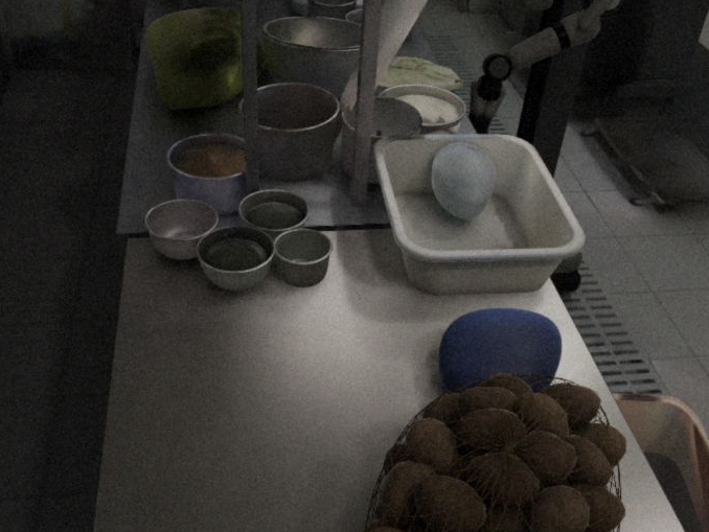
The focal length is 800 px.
Taking depth into account, what's the distance between the large metal bowl @ x=339, y=28 and the white basin @ x=473, y=234? [meters]
0.70 meters
Say how much deeper the point at x=539, y=146 sits than the point at x=703, y=444. [meters]
1.09 meters farther.
Is the distance from the camera to the white basin @ x=473, y=234 greater than the distance to the large metal bowl @ x=339, y=28? Reply YES or NO.
NO
